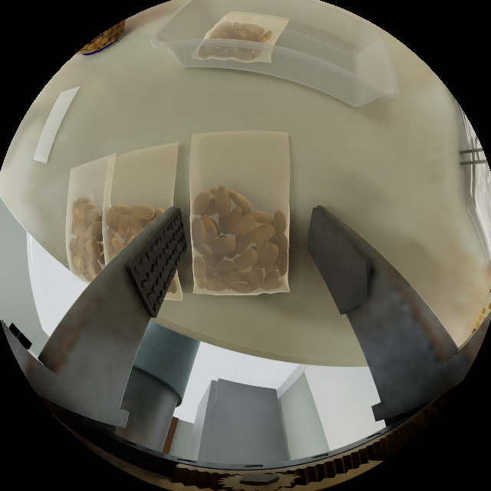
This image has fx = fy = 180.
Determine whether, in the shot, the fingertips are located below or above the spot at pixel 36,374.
above
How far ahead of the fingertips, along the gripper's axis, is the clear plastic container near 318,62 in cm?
0.9
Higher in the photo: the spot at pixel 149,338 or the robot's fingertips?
the robot's fingertips
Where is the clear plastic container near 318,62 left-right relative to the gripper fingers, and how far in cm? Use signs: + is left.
-3.8
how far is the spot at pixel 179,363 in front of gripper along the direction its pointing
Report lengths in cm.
5.5
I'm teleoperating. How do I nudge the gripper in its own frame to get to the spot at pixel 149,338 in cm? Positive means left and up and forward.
+22.2, -31.2, +9.0
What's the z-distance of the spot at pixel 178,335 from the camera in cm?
38.0
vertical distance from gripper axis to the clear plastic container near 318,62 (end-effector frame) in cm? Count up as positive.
+9.6
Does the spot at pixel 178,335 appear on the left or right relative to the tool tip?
left
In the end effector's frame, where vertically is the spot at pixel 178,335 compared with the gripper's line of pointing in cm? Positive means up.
-34.9
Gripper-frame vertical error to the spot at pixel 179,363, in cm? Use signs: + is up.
-34.6
